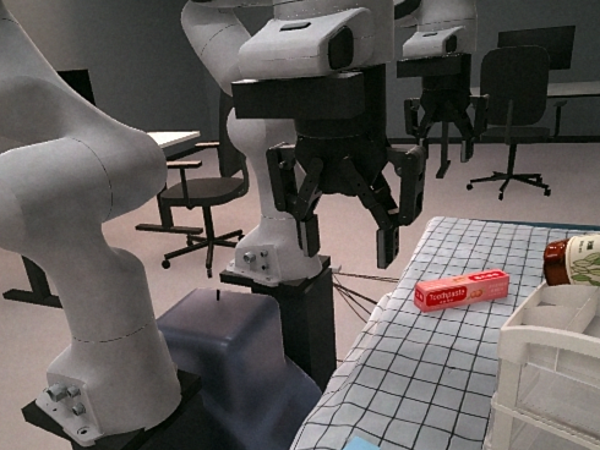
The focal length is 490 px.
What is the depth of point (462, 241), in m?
1.226
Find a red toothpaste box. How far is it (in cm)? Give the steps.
Position in the image: (435, 291)
Edge pixels: (414, 299), (509, 282)
Span in pixels = sqrt((509 - 414)^2 + (299 - 282)^2) = 97 px
Actual span: about 18.6 cm
Depth = focal length * actual span / span in pixels = 490 * 18.6 / 97 = 94.0 cm
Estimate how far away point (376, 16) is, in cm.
33.3
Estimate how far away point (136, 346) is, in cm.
64.0
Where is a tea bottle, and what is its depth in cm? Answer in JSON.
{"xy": [567, 264], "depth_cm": 52.2}
